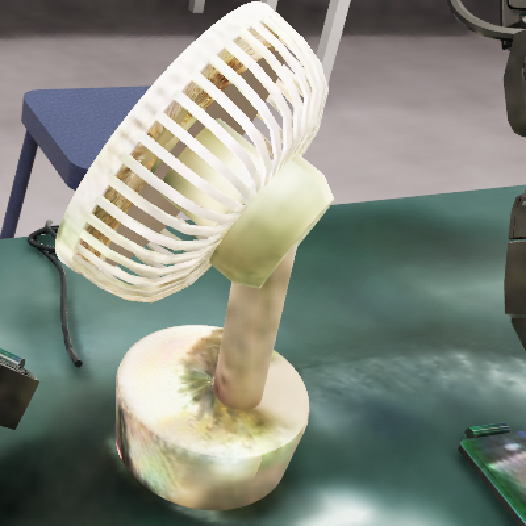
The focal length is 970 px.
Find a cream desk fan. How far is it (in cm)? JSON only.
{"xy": [242, 437], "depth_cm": 47.2}
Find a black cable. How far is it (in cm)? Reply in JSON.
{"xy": [45, 250], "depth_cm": 65.3}
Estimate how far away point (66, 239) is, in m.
0.402
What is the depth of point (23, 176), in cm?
161.5
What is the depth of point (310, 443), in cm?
54.3
